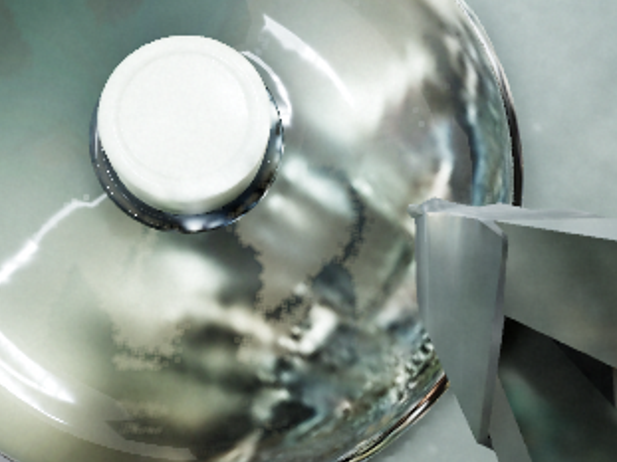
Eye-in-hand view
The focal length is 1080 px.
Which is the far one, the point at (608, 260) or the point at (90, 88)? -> That's the point at (90, 88).
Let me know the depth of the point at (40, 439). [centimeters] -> Somewhere near 16.8 centimeters.
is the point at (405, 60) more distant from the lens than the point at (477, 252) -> yes
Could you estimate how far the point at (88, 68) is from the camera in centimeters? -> I'd estimate 17.6 centimeters.
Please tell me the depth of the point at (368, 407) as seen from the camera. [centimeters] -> Roughly 17.3 centimeters.
